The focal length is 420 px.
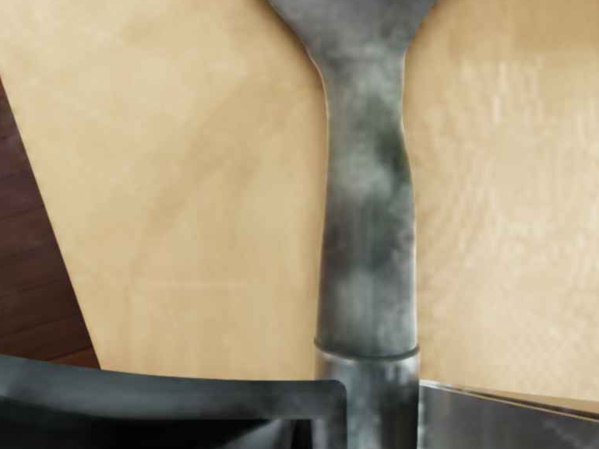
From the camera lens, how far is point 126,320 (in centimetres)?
11.4

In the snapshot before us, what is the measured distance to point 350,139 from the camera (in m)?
0.085

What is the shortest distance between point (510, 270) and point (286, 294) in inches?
2.48

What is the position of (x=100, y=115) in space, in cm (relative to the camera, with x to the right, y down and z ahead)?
(-5.4, -3.0, 11.3)

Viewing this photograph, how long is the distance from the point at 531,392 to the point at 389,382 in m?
0.071

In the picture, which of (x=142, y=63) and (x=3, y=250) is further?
(x=3, y=250)

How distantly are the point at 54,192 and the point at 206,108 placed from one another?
48mm

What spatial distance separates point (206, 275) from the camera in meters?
0.115

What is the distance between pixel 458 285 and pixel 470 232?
0.59 inches

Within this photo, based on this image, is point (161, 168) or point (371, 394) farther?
point (161, 168)

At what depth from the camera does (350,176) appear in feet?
0.269

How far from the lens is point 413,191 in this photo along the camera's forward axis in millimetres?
84

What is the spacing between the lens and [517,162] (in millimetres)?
118

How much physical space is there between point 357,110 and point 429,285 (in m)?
0.056

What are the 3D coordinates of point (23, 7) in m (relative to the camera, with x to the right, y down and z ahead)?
(-0.074, -0.058, 0.112)

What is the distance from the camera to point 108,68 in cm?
11.3

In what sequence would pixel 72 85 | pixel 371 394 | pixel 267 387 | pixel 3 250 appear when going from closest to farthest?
pixel 267 387
pixel 371 394
pixel 72 85
pixel 3 250

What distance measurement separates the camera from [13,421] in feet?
0.066

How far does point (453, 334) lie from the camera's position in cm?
11.8

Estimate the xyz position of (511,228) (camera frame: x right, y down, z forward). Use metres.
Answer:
(0.059, 0.001, 0.118)

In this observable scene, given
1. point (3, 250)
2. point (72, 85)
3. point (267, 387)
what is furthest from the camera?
point (3, 250)

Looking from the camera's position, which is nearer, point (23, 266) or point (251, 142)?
point (251, 142)
